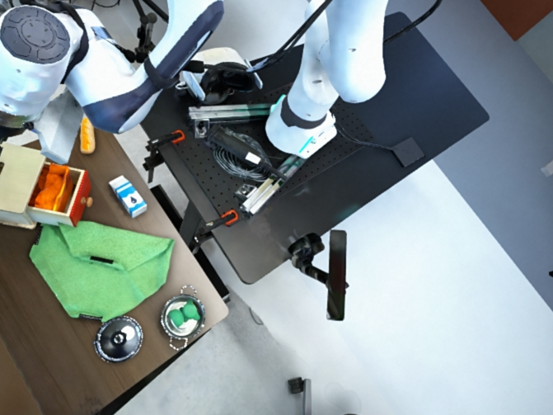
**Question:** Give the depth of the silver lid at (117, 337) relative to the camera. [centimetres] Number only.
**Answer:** 81.0

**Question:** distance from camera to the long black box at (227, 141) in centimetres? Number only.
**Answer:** 99.6

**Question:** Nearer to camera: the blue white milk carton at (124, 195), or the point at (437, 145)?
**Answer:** blue white milk carton at (124, 195)

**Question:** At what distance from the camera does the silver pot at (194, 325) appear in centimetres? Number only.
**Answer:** 88.4

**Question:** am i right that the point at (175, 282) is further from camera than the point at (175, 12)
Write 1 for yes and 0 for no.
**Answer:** 1

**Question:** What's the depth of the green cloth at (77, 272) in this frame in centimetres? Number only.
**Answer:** 84.0

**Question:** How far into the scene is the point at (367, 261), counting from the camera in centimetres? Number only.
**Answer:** 197.5

